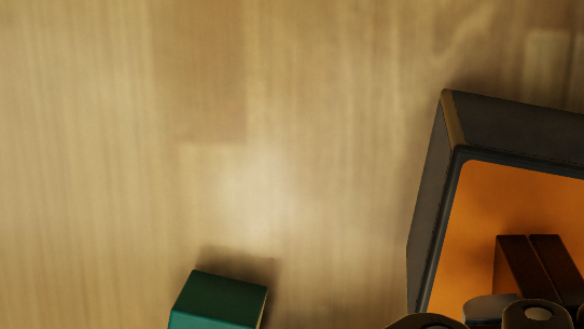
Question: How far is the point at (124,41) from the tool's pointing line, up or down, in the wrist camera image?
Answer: up 4.7 cm

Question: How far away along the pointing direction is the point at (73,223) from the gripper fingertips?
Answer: 5.6 cm

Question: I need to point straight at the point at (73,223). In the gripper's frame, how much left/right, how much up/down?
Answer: left 13.2 cm, down 1.0 cm

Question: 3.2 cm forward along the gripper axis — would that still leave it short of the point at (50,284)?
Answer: yep

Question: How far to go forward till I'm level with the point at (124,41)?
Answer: 5.3 cm

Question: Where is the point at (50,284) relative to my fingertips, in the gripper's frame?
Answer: left 14.3 cm, down 3.2 cm, forward 5.7 cm

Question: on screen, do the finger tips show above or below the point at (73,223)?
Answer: below

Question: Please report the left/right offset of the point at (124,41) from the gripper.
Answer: left 10.8 cm

